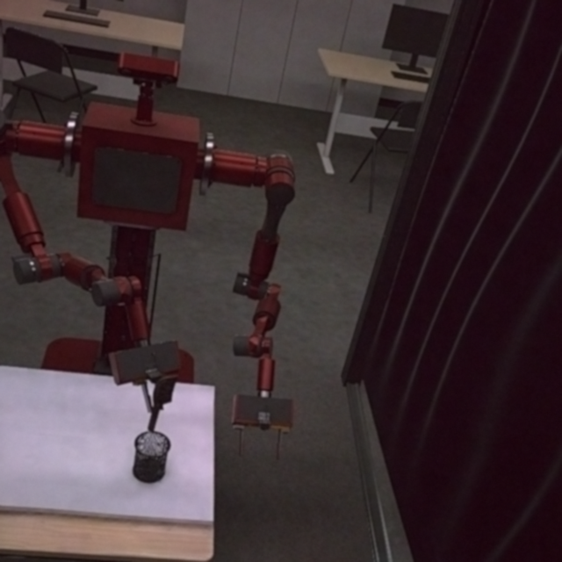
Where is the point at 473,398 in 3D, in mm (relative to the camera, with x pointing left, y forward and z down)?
(-592, 2292, 360)

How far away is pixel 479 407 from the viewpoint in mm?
2248

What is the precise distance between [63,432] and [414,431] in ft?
4.122

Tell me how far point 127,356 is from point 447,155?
1494 mm

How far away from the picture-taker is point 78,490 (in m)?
1.824

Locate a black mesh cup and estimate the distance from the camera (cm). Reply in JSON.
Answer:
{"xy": [146, 470], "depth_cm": 191.5}

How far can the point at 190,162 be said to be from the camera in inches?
78.89

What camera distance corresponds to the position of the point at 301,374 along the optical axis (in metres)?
3.417

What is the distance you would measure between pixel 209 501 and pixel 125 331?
0.895 metres

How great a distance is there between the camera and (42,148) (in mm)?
1991

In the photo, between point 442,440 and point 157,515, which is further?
point 442,440

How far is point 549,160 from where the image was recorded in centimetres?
208.3

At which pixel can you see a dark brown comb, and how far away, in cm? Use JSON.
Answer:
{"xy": [163, 385], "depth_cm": 172.5}

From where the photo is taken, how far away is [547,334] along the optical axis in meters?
1.921

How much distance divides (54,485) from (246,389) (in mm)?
1484

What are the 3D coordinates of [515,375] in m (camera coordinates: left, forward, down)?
(-0.638, 2.036, 0.258)

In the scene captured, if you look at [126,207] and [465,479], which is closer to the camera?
[126,207]

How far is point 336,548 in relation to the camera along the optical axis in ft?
8.594

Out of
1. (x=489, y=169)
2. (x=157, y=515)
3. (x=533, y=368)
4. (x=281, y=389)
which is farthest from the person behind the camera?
(x=281, y=389)
